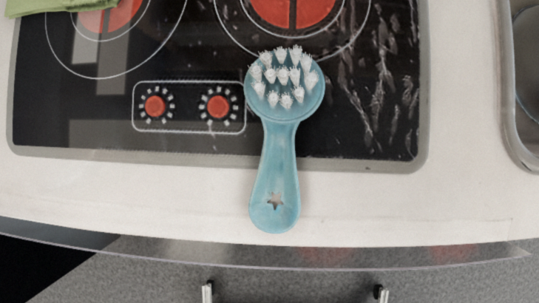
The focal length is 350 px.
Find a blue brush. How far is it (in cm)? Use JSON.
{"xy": [281, 76], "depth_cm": 15.6}
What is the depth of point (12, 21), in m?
0.19
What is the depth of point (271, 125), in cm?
17.1
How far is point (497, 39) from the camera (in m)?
0.18
